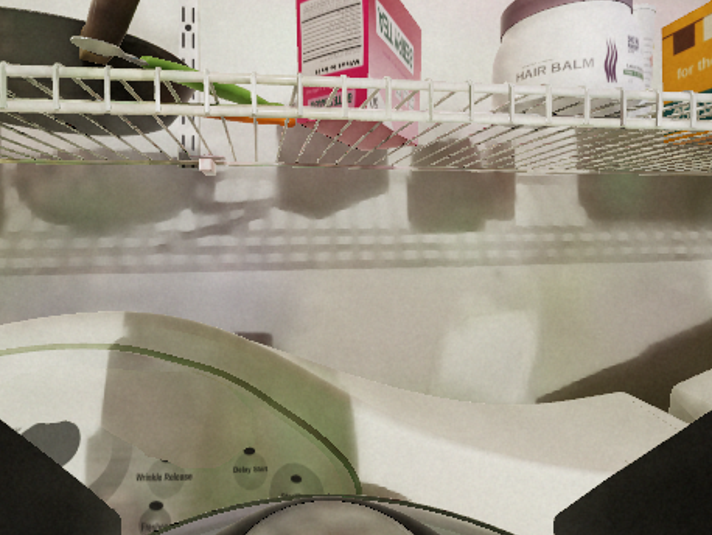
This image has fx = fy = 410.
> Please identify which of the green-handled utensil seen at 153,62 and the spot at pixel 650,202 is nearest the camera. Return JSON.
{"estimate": "green-handled utensil seen at 153,62"}
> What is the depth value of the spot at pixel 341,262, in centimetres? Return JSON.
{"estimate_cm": 57.1}
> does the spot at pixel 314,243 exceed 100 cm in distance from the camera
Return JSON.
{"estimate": false}
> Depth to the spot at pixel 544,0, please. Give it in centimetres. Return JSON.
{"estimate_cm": 30.4}
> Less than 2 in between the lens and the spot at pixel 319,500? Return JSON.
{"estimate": false}
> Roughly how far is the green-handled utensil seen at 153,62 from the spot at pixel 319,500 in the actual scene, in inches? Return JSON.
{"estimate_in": 9.2}
